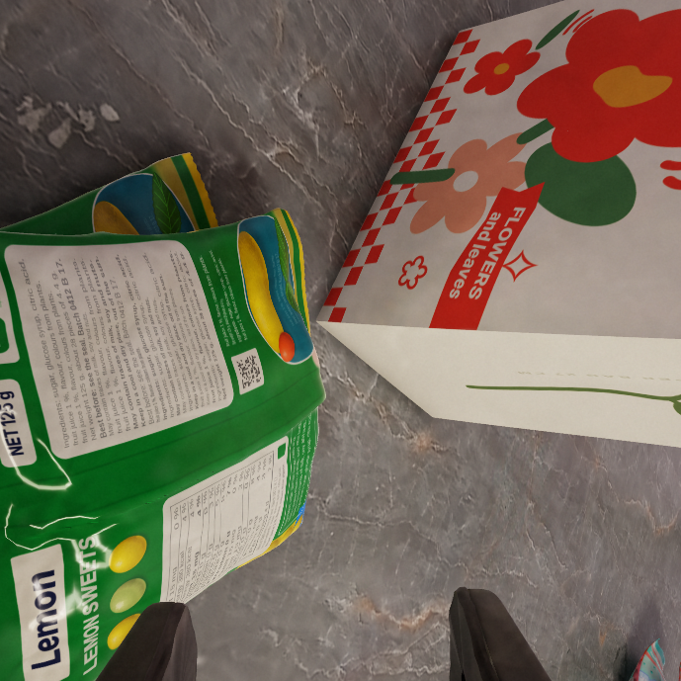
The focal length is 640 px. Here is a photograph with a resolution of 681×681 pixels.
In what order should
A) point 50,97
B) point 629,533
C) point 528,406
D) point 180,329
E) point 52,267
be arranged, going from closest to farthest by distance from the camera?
point 52,267
point 180,329
point 50,97
point 528,406
point 629,533

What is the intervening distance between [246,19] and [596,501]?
20.06 inches

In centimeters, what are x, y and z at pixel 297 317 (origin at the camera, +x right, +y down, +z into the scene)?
(-1.6, -0.9, 24.1)

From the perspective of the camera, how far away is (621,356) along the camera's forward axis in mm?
228

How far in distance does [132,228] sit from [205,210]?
0.036 meters

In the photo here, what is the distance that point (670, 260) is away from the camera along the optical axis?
0.689 ft

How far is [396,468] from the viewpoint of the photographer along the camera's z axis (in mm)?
378

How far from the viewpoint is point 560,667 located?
0.562 metres

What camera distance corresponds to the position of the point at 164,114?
25.5 cm

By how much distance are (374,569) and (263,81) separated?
0.268 meters

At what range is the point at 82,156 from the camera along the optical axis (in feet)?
0.763

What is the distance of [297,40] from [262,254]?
13.5cm

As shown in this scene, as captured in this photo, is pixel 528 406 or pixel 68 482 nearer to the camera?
pixel 68 482

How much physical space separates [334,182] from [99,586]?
0.728 ft

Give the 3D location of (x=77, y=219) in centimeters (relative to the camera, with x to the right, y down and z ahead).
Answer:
(-8.8, -4.0, 21.1)

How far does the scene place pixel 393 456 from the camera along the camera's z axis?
1.231ft

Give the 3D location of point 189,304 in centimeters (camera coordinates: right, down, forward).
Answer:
(-4.6, -1.1, 19.2)

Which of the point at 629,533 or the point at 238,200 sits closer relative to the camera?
the point at 238,200

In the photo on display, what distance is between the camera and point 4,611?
0.157m

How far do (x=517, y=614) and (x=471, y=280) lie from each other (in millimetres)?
345

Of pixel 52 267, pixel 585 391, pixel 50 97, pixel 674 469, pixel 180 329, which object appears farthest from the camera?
pixel 674 469

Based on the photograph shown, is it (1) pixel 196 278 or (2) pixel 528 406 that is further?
(2) pixel 528 406

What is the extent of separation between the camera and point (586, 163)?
253 millimetres
